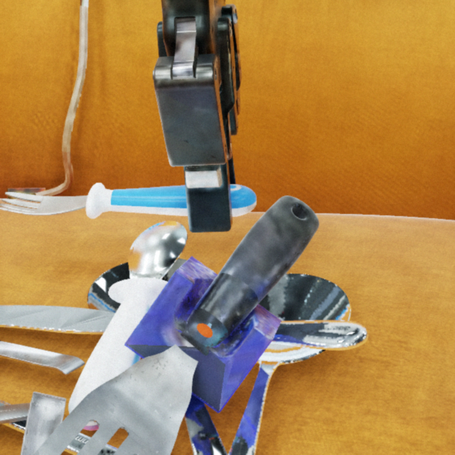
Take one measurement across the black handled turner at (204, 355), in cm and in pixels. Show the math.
Physical size ≈ 4.7 cm
Endpoints: (147, 311), (240, 383)
Apparent size = √((240 - 147)² + (383 - 311)²) = 118 px
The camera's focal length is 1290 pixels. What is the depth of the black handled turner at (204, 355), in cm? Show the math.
Distance = focal length × physical size / apparent size = 1290 × 4.7 / 118 = 51.4 cm
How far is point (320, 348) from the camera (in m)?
0.55
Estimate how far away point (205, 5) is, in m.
0.59
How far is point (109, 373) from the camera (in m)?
0.54
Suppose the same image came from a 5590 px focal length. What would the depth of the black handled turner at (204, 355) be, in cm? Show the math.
Distance = focal length × physical size / apparent size = 5590 × 4.7 / 118 = 222.7 cm
